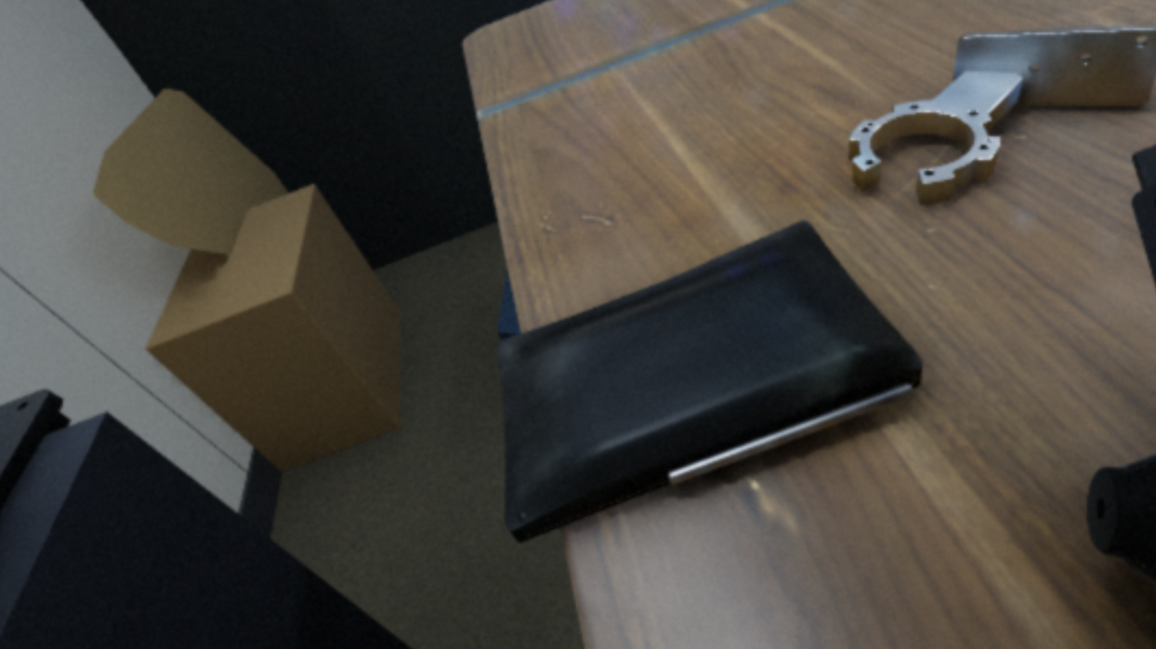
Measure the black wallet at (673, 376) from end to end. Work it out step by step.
Actual size ≈ 13.8 cm
Endpoints: (504, 440), (872, 302)
Apparent size = √((872 - 504)² + (440 - 302)²) = 393 px
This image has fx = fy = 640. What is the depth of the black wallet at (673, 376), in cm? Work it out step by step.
Depth = focal length × actual size / apparent size = 640 × 13.8 / 393 = 22.5 cm
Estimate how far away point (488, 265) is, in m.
1.910
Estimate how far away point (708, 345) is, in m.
0.220
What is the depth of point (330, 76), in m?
1.689
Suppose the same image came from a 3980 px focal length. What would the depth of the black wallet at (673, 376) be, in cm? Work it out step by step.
Depth = focal length × actual size / apparent size = 3980 × 13.8 / 393 = 139.8 cm
